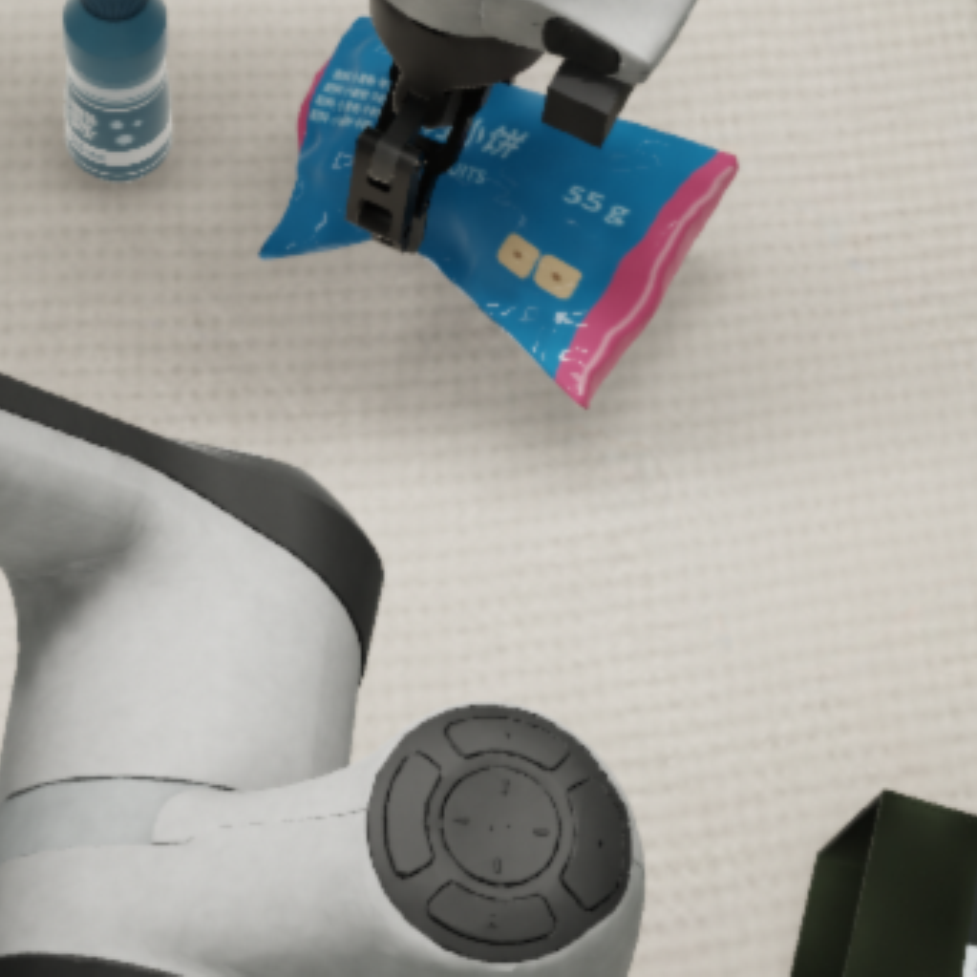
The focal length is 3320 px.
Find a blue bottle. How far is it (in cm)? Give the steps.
Pixel: (98, 118)
Endpoints: (66, 80), (168, 77)
Size in the image = √((168 − 66)² + (80 − 77)²) = 102 px
Physical size ≈ 4.3 cm
Depth = focal length × physical size / size in the image = 3320 × 4.3 / 102 = 140.0 cm
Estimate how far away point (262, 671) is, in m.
0.903
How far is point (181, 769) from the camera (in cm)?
88.0
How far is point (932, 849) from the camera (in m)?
1.276
